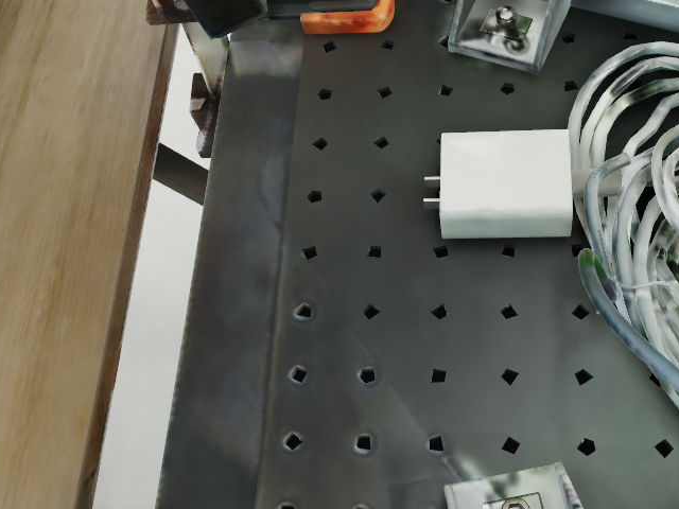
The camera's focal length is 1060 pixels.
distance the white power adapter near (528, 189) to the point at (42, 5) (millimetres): 269
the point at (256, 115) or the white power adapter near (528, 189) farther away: point at (256, 115)
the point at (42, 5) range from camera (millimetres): 519
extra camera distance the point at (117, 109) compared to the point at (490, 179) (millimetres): 88
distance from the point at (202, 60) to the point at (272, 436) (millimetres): 202
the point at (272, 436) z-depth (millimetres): 377
